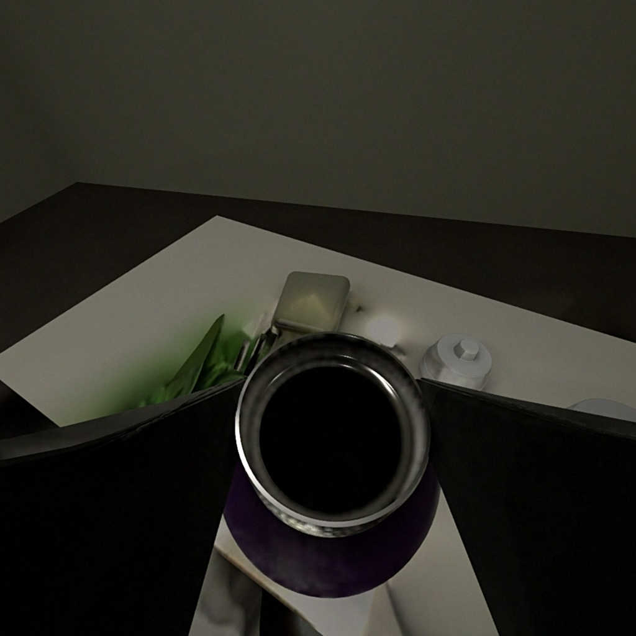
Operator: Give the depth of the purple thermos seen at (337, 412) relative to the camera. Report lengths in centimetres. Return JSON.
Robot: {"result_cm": 18.5}
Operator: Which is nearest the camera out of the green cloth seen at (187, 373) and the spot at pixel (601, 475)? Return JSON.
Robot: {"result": "spot at pixel (601, 475)"}
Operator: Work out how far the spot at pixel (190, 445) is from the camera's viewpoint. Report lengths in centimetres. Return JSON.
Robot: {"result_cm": 5.5}
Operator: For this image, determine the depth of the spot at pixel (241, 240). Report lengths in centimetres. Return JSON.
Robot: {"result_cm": 76.3}
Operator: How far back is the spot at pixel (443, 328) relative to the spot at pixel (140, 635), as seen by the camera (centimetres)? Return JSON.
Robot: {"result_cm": 51.1}
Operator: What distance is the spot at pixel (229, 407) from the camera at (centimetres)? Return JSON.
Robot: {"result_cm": 7.7}
